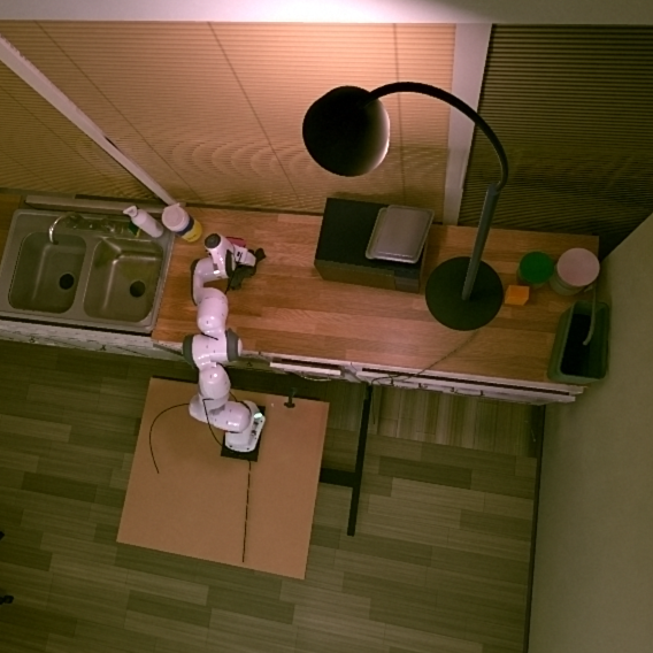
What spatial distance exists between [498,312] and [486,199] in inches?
40.25

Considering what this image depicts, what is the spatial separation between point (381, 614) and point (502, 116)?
2579mm

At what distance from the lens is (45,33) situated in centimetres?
153.1

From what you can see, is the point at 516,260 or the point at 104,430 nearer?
the point at 516,260

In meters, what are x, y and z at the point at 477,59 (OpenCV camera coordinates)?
(0.369, -0.653, 1.378)

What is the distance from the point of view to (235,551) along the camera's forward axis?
246.3cm

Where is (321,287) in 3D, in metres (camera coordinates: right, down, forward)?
(-0.023, -0.170, 2.493)

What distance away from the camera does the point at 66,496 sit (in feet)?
11.36

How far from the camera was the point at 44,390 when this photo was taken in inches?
142.36

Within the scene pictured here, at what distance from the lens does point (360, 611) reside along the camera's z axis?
3079 millimetres

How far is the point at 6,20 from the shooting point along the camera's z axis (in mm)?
1494

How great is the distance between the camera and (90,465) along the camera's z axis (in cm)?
347.5

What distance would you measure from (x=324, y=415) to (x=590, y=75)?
165.3 centimetres

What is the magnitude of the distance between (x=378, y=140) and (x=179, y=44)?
0.80m

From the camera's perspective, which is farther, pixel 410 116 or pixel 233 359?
pixel 233 359

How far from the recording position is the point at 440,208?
7.694 ft

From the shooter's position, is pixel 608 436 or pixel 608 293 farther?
pixel 608 293
